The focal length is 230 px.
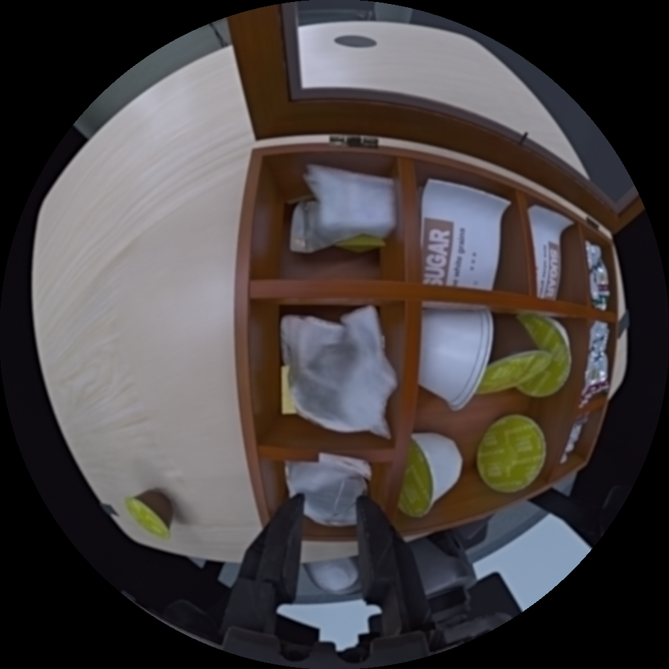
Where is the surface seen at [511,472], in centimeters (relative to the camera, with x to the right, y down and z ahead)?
(11.5, 8.9, 9.9)

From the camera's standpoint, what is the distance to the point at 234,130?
0.381ft

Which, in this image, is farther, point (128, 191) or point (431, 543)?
point (431, 543)

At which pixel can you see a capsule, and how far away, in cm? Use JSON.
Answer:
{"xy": [504, 466], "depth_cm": 10.6}

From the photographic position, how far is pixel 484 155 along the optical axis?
0.07 metres

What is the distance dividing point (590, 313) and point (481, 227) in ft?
0.32

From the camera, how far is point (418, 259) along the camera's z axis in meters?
0.08

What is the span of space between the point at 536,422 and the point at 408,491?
11.8cm

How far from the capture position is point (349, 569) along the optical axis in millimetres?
206

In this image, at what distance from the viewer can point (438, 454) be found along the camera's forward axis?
9.8 cm

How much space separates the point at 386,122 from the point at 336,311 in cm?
9.8

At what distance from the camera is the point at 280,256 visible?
12.3 cm

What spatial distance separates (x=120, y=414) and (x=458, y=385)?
0.834ft

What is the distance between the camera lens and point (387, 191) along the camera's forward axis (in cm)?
8.5

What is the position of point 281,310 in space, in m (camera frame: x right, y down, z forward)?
(-0.029, -0.013, 0.125)

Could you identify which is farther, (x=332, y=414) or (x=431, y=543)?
(x=431, y=543)

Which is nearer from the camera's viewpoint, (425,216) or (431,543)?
(425,216)

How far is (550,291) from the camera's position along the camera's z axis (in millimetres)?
102
